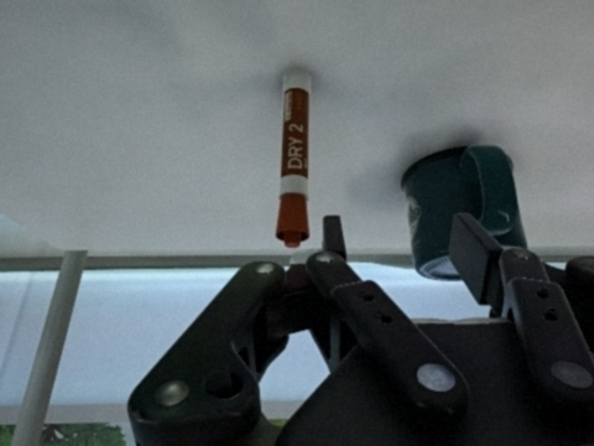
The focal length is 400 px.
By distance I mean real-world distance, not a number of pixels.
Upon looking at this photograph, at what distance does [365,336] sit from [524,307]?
1.51 inches

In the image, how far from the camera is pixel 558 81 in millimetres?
257

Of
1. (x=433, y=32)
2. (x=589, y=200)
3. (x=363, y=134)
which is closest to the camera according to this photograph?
(x=433, y=32)

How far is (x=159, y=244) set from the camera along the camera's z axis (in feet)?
1.812

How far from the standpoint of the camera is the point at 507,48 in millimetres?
235

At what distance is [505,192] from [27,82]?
0.335 metres

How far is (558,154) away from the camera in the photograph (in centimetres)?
33.5

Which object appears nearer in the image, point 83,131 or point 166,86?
point 166,86

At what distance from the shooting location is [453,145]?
32.8 cm

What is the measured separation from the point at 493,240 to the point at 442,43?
0.154 m

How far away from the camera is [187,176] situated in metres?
0.386

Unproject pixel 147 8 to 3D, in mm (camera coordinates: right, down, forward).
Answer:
(-81, -117, 223)

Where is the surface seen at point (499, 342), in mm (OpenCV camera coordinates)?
(46, 27, 86)

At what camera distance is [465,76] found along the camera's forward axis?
257 millimetres

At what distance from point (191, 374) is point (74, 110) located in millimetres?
288

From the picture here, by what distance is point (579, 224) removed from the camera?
0.472 metres

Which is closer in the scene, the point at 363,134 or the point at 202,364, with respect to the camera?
the point at 202,364
